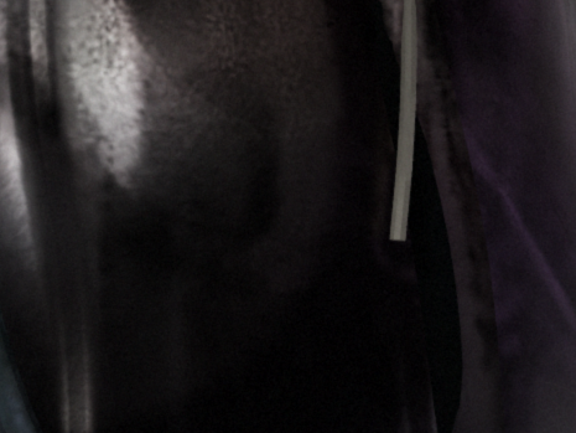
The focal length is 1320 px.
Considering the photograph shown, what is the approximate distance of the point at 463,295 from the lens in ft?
0.617

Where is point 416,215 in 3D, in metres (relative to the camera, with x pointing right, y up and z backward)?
(0.018, 0.000, -0.184)

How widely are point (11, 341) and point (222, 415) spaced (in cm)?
3.0

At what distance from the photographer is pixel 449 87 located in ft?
0.594

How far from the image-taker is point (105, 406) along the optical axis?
0.565 ft

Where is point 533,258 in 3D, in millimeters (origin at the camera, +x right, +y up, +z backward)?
(32, -5, -175)

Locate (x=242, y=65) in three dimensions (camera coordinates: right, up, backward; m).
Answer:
(-0.006, 0.020, -0.170)

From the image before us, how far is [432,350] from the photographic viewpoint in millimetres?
188

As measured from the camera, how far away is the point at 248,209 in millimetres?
173

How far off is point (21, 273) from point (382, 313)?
1.95 inches

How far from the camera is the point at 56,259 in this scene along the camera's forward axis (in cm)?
16.9

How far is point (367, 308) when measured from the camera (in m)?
0.182

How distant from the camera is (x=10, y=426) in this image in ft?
0.317

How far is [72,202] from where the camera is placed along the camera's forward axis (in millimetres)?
167
